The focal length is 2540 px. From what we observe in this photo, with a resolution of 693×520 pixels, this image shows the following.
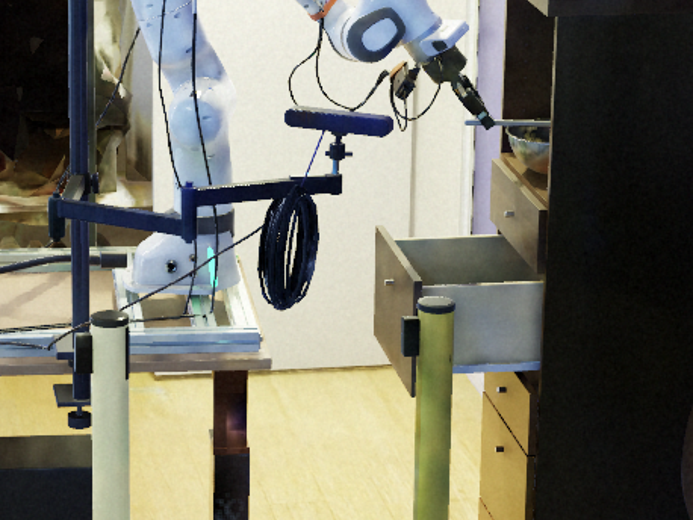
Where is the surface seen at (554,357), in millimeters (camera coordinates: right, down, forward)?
(382, 179, 4654)

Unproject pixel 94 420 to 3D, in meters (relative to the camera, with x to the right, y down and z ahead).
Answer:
(-0.419, 0.268, 4.204)

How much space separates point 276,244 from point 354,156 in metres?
2.710

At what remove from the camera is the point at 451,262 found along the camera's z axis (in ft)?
16.091

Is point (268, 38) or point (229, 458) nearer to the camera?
point (229, 458)

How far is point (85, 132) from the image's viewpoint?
4.300 metres

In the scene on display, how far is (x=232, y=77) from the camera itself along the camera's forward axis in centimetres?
661.5

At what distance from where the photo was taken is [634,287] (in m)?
4.642

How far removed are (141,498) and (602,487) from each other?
1632mm

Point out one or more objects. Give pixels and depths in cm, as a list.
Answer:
- barrier post (430, 493): 435.1 cm

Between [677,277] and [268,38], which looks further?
[268,38]

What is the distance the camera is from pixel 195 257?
15.205 feet

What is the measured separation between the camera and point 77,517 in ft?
15.418

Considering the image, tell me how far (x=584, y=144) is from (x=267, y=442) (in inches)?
82.21

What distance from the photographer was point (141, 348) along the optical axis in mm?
4524

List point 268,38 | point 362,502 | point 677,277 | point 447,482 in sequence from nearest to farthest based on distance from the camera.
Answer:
point 447,482, point 677,277, point 362,502, point 268,38

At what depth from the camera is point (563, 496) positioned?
15.569 ft

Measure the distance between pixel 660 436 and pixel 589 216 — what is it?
0.464 m
